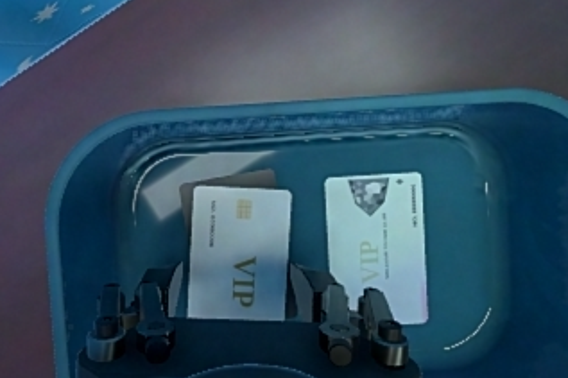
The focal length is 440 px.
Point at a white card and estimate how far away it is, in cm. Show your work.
Position in the image: (248, 231)
Endpoints: (190, 251), (288, 256)
Size in pixels = √((288 − 190)² + (256 − 251)²) = 98 px
Physical size ≈ 5.4 cm
Distance = focal length × physical size / size in pixels = 440 × 5.4 / 98 = 24.2 cm
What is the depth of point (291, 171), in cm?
24.5
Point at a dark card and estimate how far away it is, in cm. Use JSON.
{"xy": [187, 192], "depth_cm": 24.3}
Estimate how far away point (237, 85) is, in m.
0.251
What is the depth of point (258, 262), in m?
0.243
